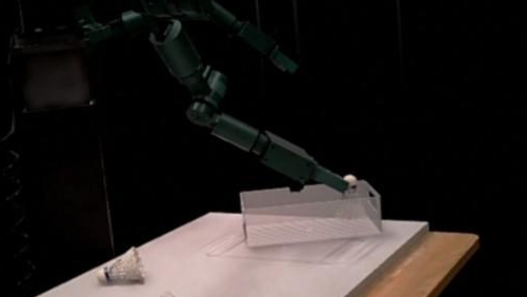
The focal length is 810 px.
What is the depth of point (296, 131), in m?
2.776
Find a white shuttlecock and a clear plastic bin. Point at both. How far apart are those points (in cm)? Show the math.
White shuttlecock: at (134, 272), depth ≈ 136.8 cm
Clear plastic bin: at (339, 216), depth ≈ 149.5 cm
Gap in the image plane ≈ 38.2 cm
Depth gap = 149.5 − 136.8 = 12.7 cm
Total distance = √(gap in the image plane² + depth gap²) = √(38.2² + 12.7²) = 40.3 cm
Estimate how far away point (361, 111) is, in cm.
254.3
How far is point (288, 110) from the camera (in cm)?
277.4
